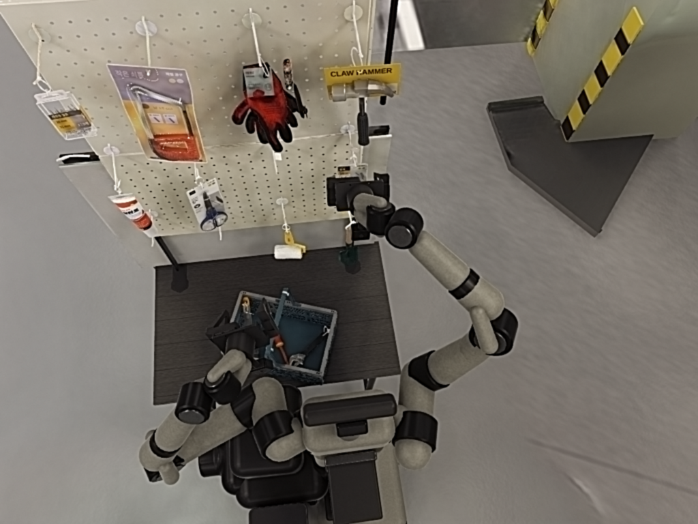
* **the spot at [208, 179]–the hacksaw at [172, 124] distance:** 32 cm
* **depth at the hacksaw at [172, 124]:** 100 cm
* **the spot at [337, 519]/the hammer at [386, 78] closer to camera:** the hammer at [386, 78]
* **the paint roller at [290, 252] distance from viewpoint:** 157 cm
* **the spot at [230, 265] vs the spot at [208, 179] nearer:** the spot at [208, 179]
